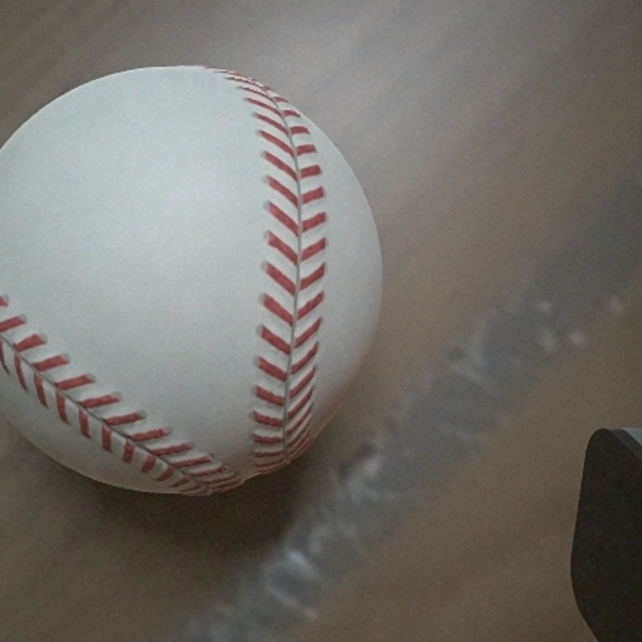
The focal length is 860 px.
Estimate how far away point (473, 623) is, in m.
0.18
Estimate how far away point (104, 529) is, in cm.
18.2
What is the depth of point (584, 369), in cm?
18.8
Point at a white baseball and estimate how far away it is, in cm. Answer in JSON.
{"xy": [192, 245], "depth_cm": 11.8}
